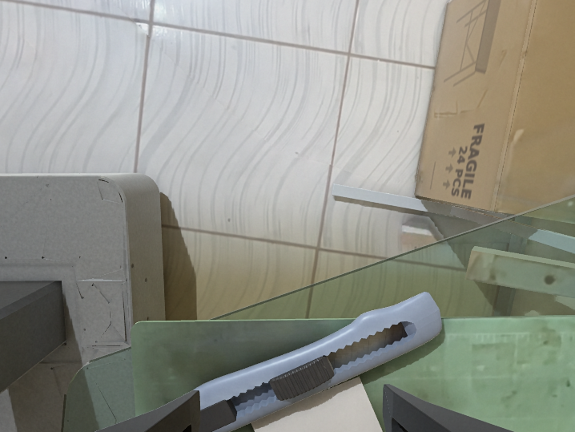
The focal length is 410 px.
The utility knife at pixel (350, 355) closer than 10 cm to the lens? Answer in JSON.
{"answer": false}
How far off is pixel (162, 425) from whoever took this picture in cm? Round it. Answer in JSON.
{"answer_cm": 13}
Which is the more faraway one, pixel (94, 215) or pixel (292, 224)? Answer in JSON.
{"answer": "pixel (292, 224)"}
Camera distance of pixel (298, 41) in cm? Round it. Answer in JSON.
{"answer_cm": 91}
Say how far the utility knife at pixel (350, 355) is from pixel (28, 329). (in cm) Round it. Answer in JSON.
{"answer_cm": 62}
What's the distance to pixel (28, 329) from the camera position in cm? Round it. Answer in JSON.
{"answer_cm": 65}
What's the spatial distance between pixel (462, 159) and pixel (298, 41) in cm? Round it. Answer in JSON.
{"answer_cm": 46}
